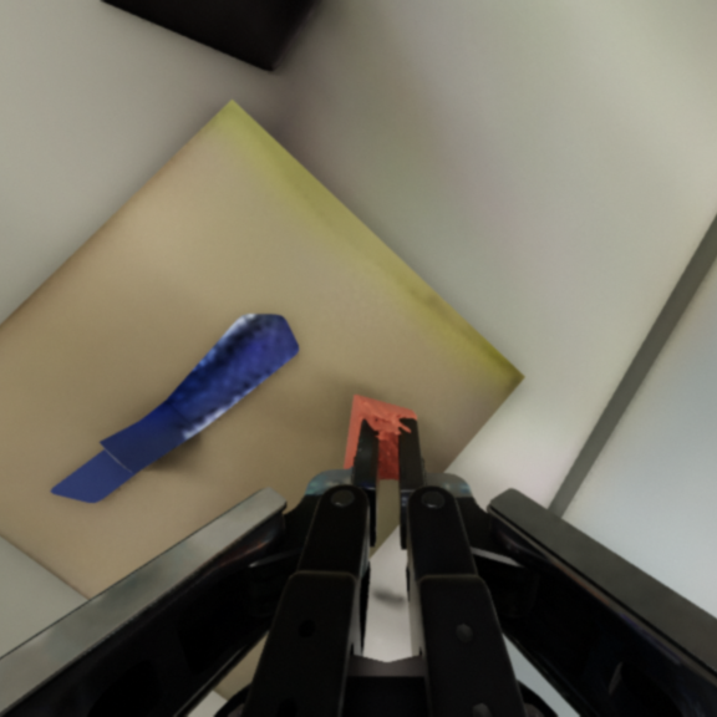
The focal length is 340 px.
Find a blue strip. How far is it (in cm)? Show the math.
Position in the image: (253, 356)
Opposite edges: (66, 497), (286, 321)
Size in the image = √((286 − 66)² + (497 − 321)²) = 282 px
Real size ≈ 11.1 cm
Depth = focal length × real size ÷ size in the image = 340 × 11.1 ÷ 282 = 13.4 cm
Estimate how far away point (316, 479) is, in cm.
9.2
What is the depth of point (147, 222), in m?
0.14
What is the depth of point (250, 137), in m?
0.14
